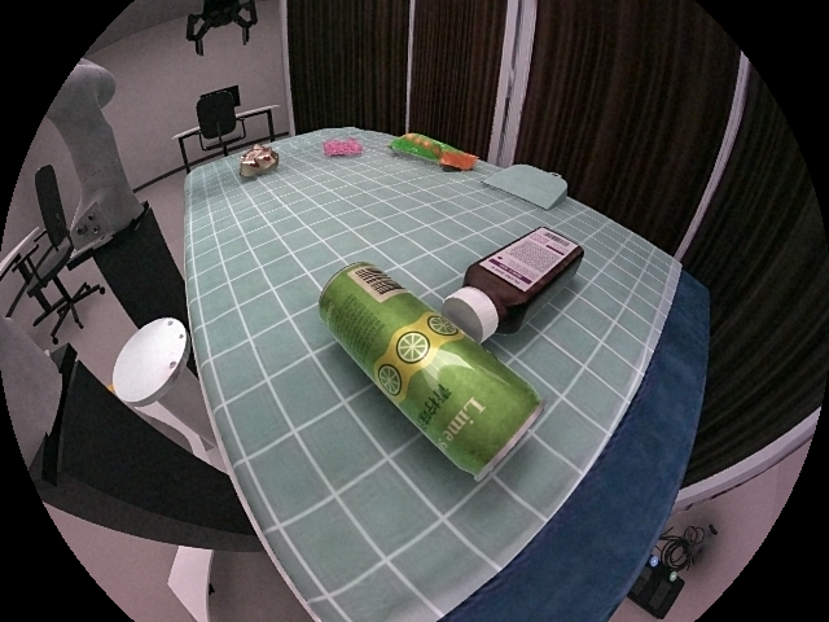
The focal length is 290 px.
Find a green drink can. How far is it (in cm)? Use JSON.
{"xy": [452, 381], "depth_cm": 12.5}
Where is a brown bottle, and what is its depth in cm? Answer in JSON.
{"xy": [523, 281], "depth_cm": 20.2}
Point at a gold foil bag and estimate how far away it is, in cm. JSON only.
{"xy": [264, 161], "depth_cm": 49.3}
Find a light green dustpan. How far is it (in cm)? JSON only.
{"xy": [523, 184], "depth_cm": 44.1}
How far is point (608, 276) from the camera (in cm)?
28.6
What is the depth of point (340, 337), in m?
0.169
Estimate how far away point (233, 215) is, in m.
0.370
